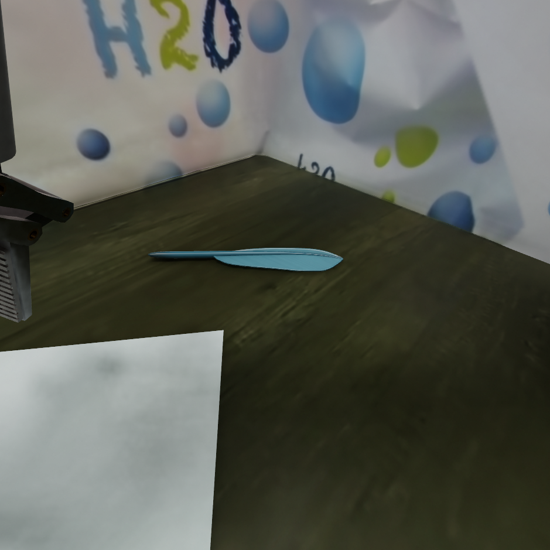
1. Under 460 mm from the camera, the blue feather quill pen at x=286, y=255? Write 1 for yes and 0 for no.
1
2. Depth estimate for the spot at pixel x=88, y=249, please. (Unit: millimetres) Digits only.
353
3. camera to the spot at pixel x=37, y=379 distance pls
(Unit: millimetres) Digits only.
233
4. How far would I have to move to get from the blue feather quill pen at x=286, y=255 to the spot at pixel x=361, y=548 in a straight line in millimetres? Digits only.
238
5. The spot at pixel x=392, y=289 — depth in millimetres? Digits only.
293
6. Estimate the distance between the camera and the spot at pixel x=316, y=243. (Unit: millimetres) Digits only.
354
